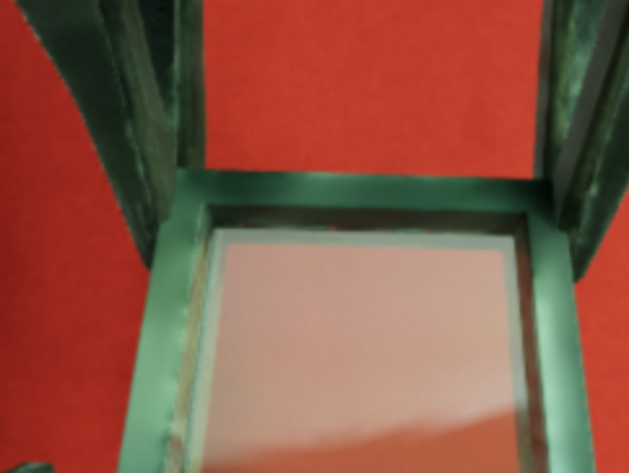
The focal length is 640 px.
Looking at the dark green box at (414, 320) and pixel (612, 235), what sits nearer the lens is the dark green box at (414, 320).
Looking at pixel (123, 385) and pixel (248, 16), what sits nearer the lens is pixel (123, 385).
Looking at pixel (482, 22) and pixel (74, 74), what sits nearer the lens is pixel (74, 74).
